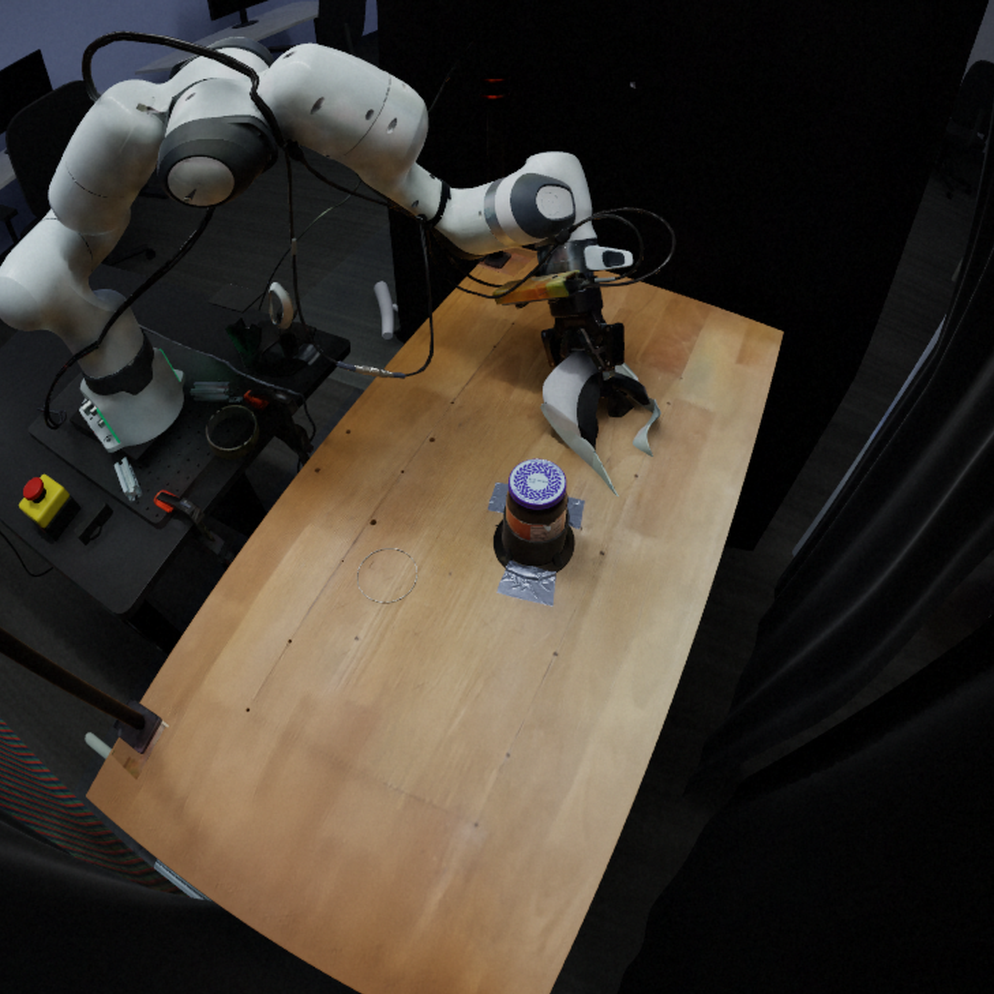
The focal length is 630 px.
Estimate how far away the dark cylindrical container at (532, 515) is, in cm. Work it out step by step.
True size ≈ 7.0 cm
Opposite edges: (506, 515), (565, 517)
Size in pixels = √((565 − 506)² + (517 − 515)²) = 59 px
Depth = focal length × true size ÷ size in pixels = 630 × 7.0 ÷ 59 = 74.7 cm
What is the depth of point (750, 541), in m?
1.795
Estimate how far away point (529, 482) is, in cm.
71.1
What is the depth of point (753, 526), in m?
1.733
